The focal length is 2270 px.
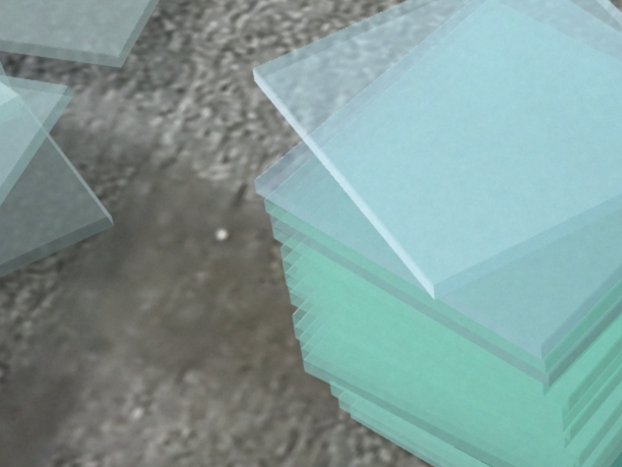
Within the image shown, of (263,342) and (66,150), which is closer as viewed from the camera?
(263,342)

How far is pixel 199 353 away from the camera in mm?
684

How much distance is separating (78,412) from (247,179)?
0.103 m

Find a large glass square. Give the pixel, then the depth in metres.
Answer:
(460,150), 0.585 metres

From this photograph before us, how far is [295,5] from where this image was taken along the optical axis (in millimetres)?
785

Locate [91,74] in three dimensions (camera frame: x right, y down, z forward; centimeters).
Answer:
(-7.4, -5.4, 77.2)

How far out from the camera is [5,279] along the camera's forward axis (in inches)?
28.05

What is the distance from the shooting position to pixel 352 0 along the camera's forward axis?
78.4 cm

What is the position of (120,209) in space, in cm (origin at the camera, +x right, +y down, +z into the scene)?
(-6.1, -0.8, 72.8)

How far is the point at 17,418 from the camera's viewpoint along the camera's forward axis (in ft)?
2.211

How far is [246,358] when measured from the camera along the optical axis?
2.232ft

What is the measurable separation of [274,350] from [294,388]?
16mm

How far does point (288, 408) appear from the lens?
0.666m

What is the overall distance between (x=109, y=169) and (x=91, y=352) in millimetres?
77

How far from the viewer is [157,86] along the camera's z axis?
765 mm

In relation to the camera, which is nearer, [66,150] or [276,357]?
[276,357]
